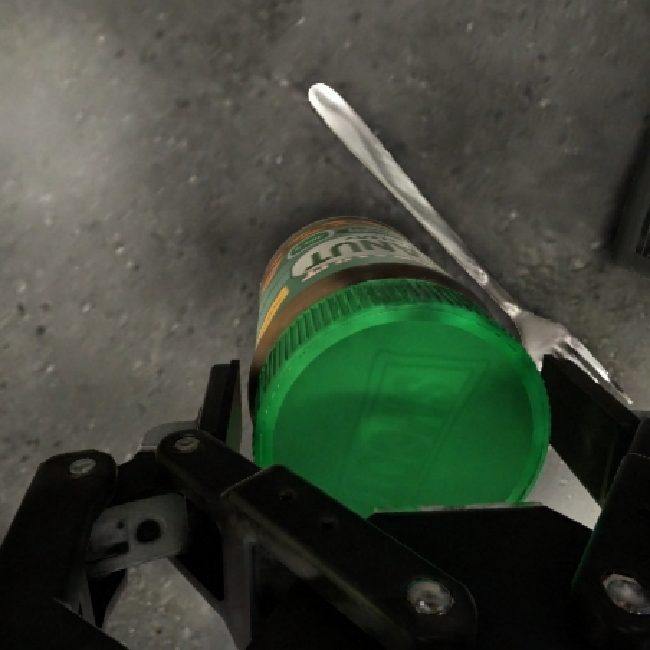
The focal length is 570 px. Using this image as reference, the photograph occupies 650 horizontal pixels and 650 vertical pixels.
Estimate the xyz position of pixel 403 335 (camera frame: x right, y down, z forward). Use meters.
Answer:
(0.017, 0.002, 0.126)

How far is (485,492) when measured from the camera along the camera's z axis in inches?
5.54

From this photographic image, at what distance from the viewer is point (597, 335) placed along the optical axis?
26.9cm

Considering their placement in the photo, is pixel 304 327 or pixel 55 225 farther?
pixel 55 225

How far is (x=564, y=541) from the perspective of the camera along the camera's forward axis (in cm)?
9.1

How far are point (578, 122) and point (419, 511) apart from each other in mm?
203

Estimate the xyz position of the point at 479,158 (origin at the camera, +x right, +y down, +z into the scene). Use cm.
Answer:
(6.6, -7.0, 23.9)

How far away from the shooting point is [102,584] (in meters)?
0.107

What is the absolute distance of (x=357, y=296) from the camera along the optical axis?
13.0 centimetres

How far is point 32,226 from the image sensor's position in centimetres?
23.3

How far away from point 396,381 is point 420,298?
2.0cm

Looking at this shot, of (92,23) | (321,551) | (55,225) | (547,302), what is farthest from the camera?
(547,302)

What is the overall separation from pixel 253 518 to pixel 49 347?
199mm

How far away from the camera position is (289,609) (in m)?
0.079

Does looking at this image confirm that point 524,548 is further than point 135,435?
No

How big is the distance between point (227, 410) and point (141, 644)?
0.812 ft

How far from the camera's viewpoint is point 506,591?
0.082 metres
